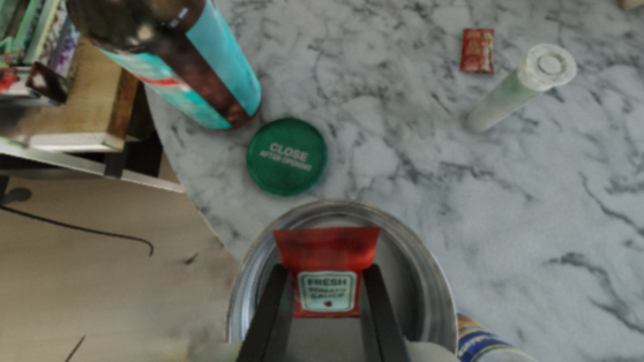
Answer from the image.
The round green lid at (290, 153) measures 8.6 centimetres across.
